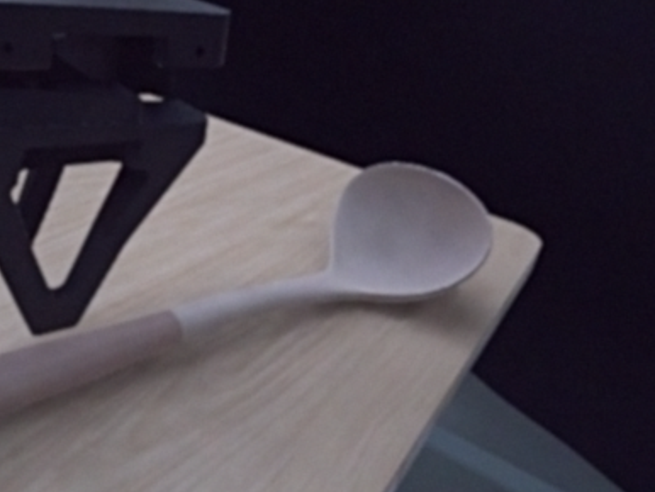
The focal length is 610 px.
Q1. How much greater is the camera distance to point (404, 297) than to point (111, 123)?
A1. about 175 mm

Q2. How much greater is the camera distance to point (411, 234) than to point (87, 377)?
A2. about 144 mm

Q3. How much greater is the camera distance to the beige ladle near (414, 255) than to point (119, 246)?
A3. about 181 mm

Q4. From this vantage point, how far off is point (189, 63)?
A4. about 137 mm

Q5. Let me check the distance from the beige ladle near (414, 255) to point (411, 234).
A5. about 13 mm

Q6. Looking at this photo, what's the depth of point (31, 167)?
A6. about 138 mm

